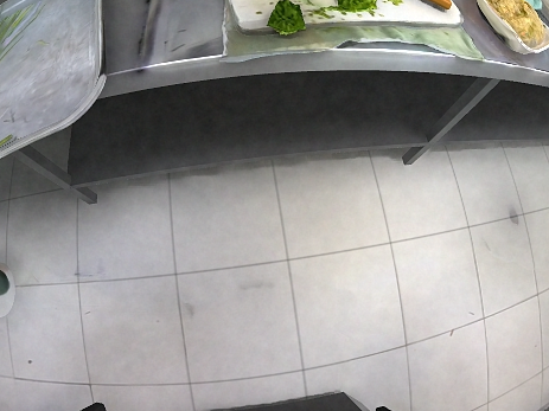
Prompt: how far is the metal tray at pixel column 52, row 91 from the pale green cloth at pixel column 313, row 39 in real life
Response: 326 millimetres.

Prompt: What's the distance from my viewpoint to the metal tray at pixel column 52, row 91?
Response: 306 millimetres.

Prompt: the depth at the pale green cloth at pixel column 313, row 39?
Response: 343 millimetres.

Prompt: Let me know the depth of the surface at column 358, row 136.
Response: 1029 millimetres.

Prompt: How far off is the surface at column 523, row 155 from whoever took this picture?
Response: 1341 millimetres.

